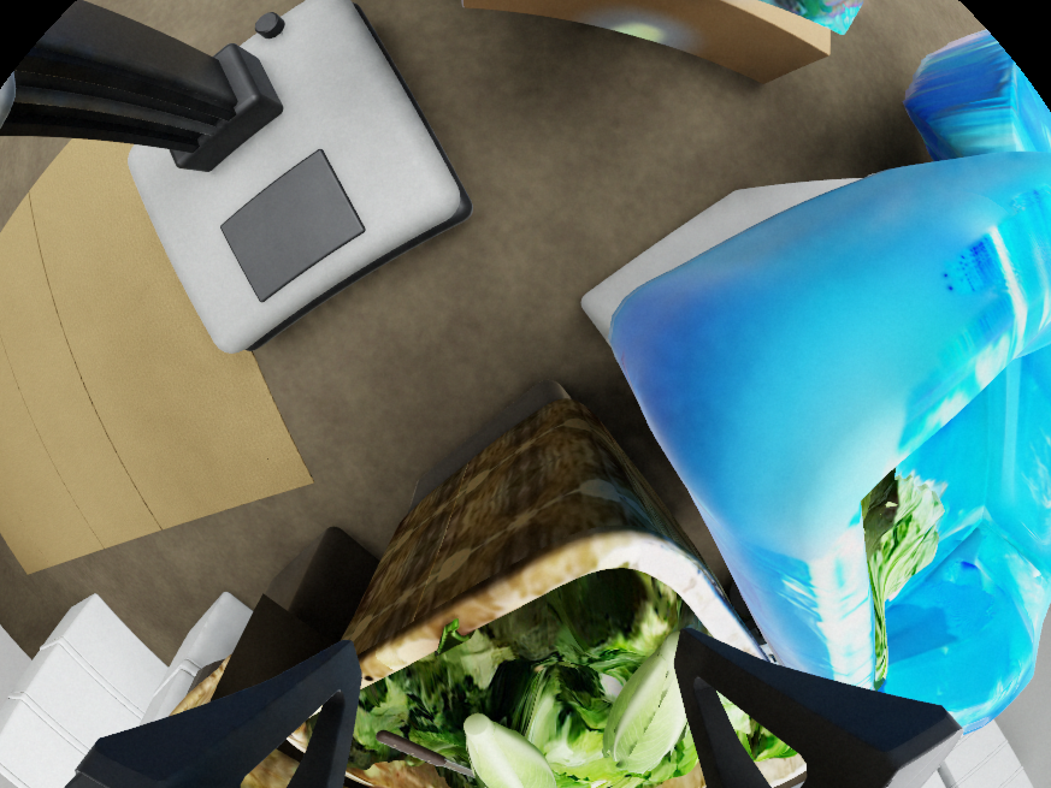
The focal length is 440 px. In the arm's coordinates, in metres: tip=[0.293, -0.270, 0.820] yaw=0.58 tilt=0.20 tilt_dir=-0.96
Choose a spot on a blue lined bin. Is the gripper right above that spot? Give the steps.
Blue lined bin: pixel (958, 302)
Where the gripper would land: (501, 300)
Offset right in the image ≈ 0.203 m
Offset up in the image ≈ 0.102 m
Image right, in the arm's axes = (cos(yaw), sin(yaw)) = (cos(0.58), sin(0.58)) = (0.836, 0.548)
Image up, in the arm's axes = (-sin(yaw), cos(yaw)) = (-0.548, 0.836)
Move = offset right × image right + offset up × image up = 0.203 × (0.836, 0.548) + 0.102 × (-0.548, 0.836) = (0.114, 0.197) m
Goal = tip + move = (0.293, -0.270) + (0.114, 0.197) = (0.407, -0.073) m
Length of the move = √(0.114² + 0.197²) = 0.228 m
Lined up (within 0.02 m)? 0.228 ≥ 0.02, so no
